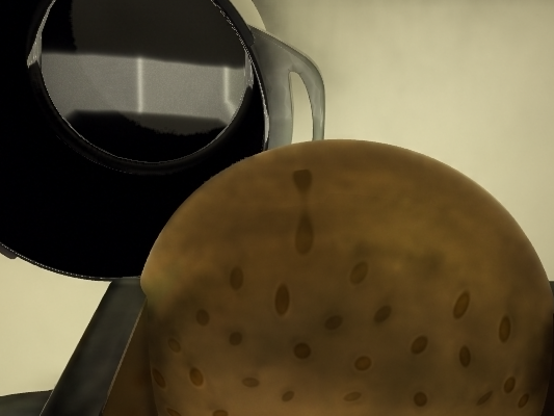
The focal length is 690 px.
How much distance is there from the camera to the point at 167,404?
0.104 m

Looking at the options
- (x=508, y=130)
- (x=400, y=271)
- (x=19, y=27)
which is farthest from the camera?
(x=508, y=130)

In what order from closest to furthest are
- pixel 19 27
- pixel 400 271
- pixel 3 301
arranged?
pixel 400 271, pixel 19 27, pixel 3 301

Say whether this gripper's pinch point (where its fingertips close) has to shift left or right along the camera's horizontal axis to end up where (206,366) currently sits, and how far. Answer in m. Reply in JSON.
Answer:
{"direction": "left", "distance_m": 0.020}

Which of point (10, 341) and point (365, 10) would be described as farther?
point (10, 341)

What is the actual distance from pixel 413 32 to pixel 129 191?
0.452ft

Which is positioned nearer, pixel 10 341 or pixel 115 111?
pixel 115 111

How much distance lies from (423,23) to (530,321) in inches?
8.42

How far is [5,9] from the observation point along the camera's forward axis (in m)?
0.264

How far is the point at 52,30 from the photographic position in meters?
0.286

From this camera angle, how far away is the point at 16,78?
0.288 metres

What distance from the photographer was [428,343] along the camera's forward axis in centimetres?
8.9

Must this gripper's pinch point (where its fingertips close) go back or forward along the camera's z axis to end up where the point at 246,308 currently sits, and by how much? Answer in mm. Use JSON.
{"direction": "back", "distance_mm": 25}

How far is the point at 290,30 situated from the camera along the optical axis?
0.286 meters

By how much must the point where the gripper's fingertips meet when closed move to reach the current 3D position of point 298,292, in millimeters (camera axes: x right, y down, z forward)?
(-7, -7, -27)

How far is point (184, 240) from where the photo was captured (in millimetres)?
96

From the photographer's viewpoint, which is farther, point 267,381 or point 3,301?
point 3,301

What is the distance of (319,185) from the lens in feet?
0.295

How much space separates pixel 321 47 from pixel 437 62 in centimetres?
4.9

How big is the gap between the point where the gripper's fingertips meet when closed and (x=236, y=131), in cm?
19.3

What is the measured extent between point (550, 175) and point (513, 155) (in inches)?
0.79

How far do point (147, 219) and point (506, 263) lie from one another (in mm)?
204

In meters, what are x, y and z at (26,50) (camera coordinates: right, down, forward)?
(-0.103, -0.065, 0.288)

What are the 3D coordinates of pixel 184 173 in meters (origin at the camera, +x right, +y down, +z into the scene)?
(-0.041, -0.015, 0.306)

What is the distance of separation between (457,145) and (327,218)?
230 mm

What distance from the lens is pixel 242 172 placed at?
96mm

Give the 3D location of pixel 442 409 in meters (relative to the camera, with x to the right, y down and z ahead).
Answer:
(0.022, 0.027, 0.092)
